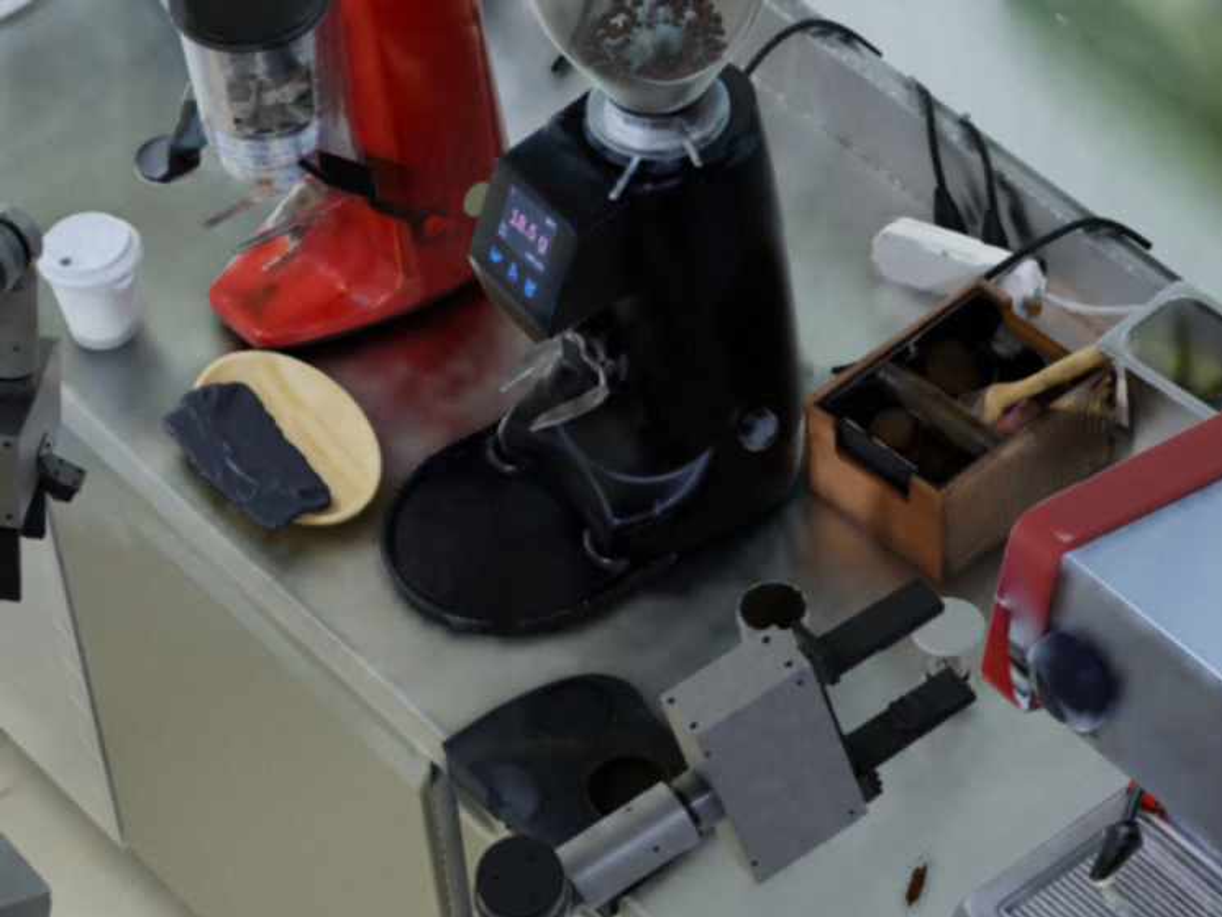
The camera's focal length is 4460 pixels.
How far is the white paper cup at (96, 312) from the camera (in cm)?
372.7
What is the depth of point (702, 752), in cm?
262.6
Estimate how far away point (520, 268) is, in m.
3.447
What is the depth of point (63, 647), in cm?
416.6
